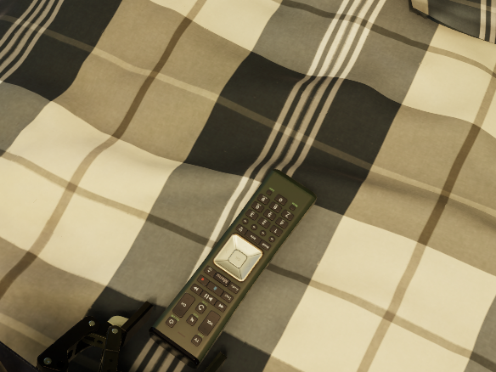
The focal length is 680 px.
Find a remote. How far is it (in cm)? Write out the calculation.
Position in the image: (210, 302)
Edge pixels: (170, 353), (294, 179)
Apparent span = sqrt((294 - 170)**2 + (353 - 179)**2) = 214 px
True span ~ 18.8 cm
Distance = focal length * true span / apparent span = 680 * 18.8 / 214 = 59.7 cm
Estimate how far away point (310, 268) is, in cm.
62.9
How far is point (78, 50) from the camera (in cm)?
69.8
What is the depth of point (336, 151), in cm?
66.8
